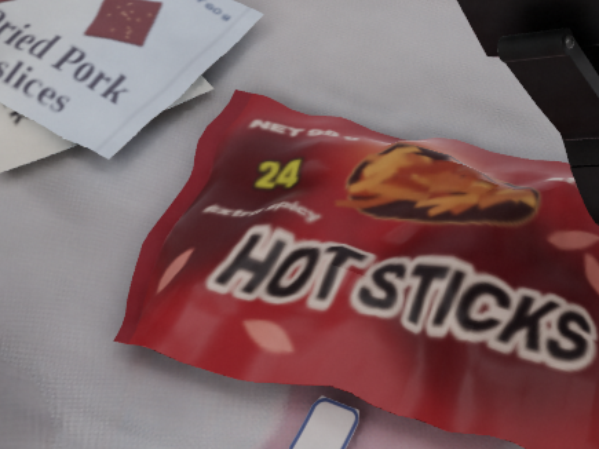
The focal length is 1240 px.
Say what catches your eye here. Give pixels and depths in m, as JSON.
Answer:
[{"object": "white sticker", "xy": [320, 424], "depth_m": 0.482}, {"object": "white snack packet", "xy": [80, 6], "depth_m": 0.625}, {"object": "red snack packet", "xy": [376, 260], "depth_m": 0.495}]

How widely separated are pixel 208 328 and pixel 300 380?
0.142 ft

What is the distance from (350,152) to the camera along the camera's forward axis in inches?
21.10

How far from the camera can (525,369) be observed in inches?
18.27

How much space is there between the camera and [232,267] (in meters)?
0.500

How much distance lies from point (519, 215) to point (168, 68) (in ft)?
0.645

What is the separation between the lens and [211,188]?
54.3 centimetres

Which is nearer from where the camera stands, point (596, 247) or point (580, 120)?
point (580, 120)

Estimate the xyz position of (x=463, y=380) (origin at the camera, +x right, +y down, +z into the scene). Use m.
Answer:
(0.061, 0.058, 0.464)

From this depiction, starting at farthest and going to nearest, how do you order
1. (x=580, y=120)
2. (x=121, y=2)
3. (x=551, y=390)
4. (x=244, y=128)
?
(x=121, y=2)
(x=244, y=128)
(x=551, y=390)
(x=580, y=120)

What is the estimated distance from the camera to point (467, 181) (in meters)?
0.510

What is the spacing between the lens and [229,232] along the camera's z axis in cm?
51.4

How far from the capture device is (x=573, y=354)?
0.468 m

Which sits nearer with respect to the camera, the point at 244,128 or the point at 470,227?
the point at 470,227

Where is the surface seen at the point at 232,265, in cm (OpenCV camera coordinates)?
(-2.7, 1.7, 50.1)

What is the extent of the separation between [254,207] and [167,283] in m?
0.052

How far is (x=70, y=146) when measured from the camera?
22.82 inches

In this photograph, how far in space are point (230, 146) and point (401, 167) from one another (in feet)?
0.269
